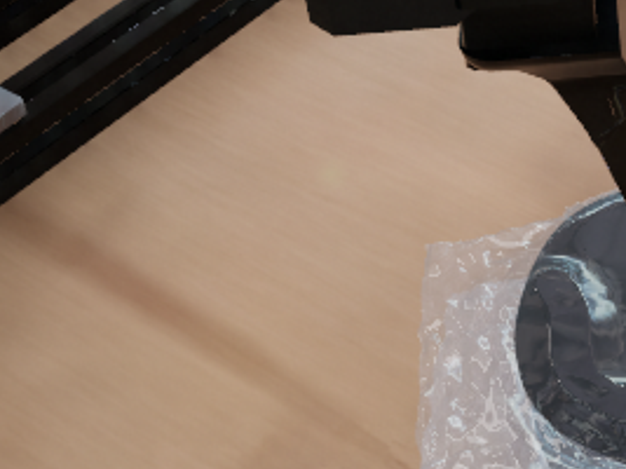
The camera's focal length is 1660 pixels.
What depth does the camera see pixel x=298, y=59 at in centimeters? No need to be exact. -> In camera coordinates, pixel x=298, y=59 has a depth of 51 cm.
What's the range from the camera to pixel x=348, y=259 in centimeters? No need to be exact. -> Pixel x=348, y=259 lies at roughly 44 cm from the camera.
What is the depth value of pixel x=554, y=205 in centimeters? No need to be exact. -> Along the camera's viewing axis, pixel x=554, y=205 is 45 cm out.
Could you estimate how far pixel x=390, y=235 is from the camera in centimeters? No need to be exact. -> The distance between the lens and pixel x=390, y=235 is 45 cm.
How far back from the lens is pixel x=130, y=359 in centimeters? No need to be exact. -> The scene depth at pixel x=130, y=359 is 43 cm.
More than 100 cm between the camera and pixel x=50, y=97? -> Nope
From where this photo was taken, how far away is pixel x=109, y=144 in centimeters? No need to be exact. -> From where the picture was taken, pixel x=109, y=144 is about 49 cm away.
